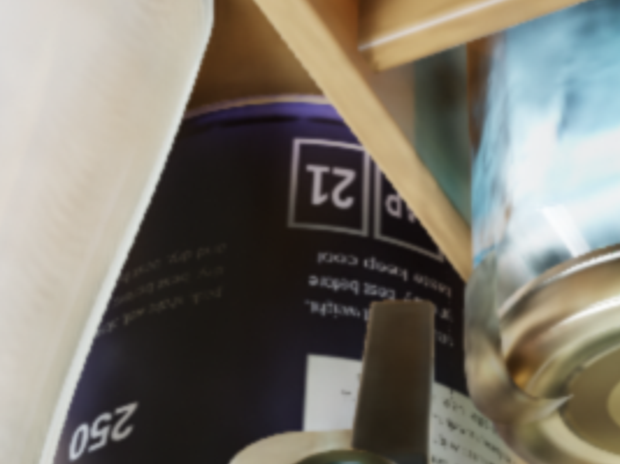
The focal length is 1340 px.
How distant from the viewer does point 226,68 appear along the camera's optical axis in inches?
9.11

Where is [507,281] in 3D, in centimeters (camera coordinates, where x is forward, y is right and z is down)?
(17.1, 2.5, 0.6)

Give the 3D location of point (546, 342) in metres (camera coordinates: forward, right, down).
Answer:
(0.154, 0.027, 0.013)

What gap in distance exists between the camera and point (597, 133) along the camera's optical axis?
16.5 cm

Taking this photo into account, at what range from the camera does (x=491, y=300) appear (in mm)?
164

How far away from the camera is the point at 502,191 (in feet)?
0.568

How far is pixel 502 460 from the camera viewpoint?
205 millimetres

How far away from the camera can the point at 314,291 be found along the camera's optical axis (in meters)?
0.206

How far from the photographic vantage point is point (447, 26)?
17.1cm

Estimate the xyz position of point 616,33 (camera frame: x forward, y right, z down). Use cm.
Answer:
(17.5, 4.1, -2.6)

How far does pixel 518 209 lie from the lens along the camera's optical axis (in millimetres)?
164

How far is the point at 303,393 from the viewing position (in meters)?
0.194
